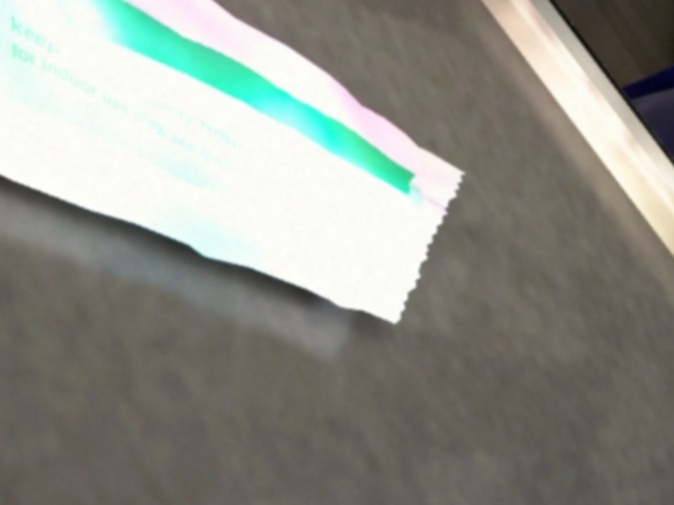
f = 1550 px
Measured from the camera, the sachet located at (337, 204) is 174 millimeters away.
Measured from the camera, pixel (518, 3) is 241 millimeters away.
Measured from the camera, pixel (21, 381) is 129 millimeters away.
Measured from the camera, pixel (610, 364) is 220 millimeters away.
